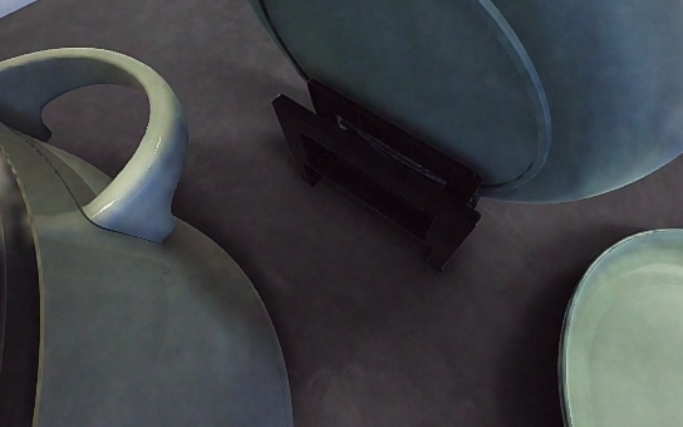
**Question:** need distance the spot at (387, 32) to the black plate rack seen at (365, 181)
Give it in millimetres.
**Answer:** around 98mm

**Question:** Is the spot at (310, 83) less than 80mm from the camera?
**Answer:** nope

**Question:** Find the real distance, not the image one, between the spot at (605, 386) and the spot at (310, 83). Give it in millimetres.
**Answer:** around 224mm

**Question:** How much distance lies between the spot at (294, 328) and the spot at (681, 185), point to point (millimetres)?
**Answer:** around 304mm

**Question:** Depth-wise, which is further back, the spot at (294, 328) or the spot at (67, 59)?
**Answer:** the spot at (294, 328)

